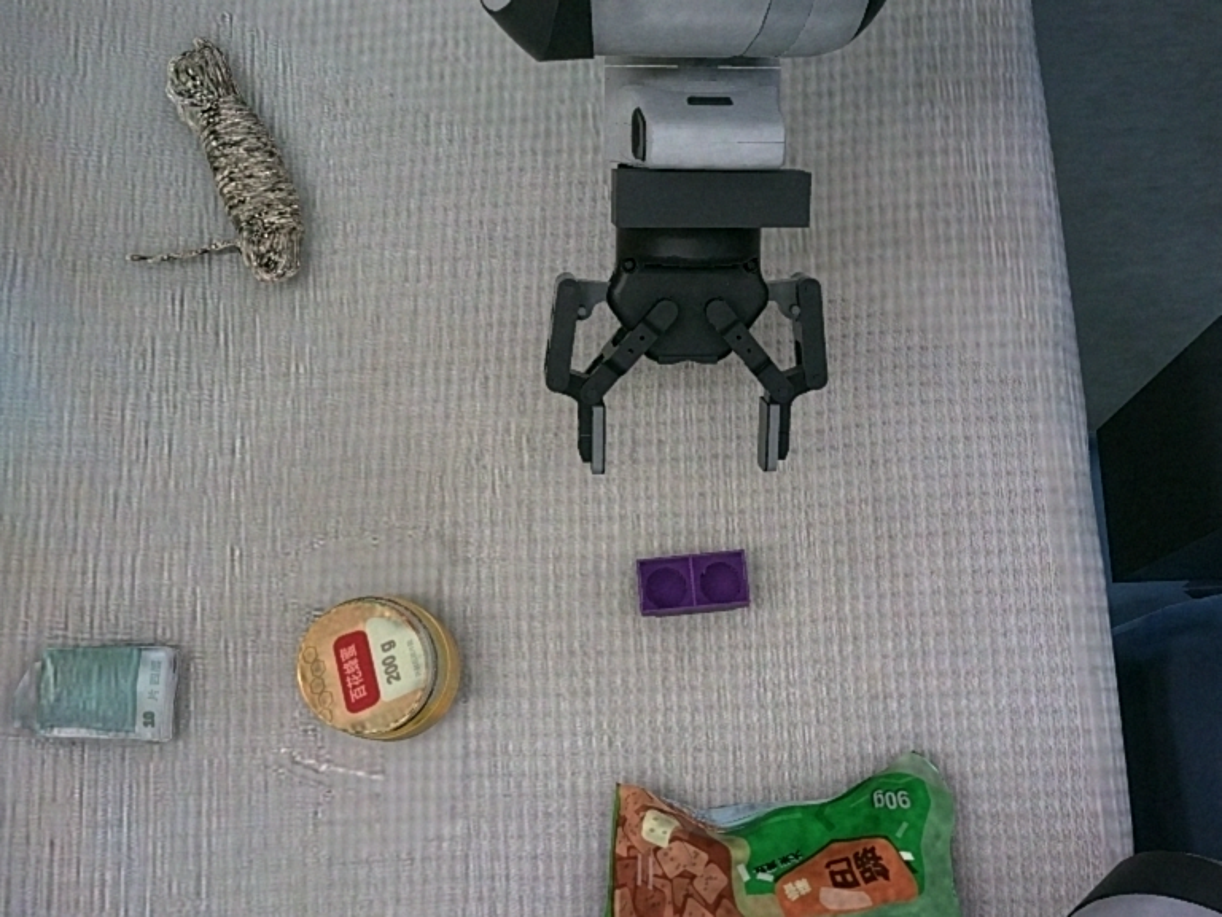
Question: What does the purple brick measure across?
A) 0.114 meters
B) 0.019 meters
C) 0.035 meters
D) 0.063 meters
Answer: C)

Question: What's the real length of the purple brick, longest dimension?
A) 0.206 meters
B) 0.064 meters
C) 0.115 meters
D) 0.036 meters
Answer: B)

Question: At what distance from the camera does the purple brick appear?
A) 1.215 meters
B) 0.839 meters
Answer: B)

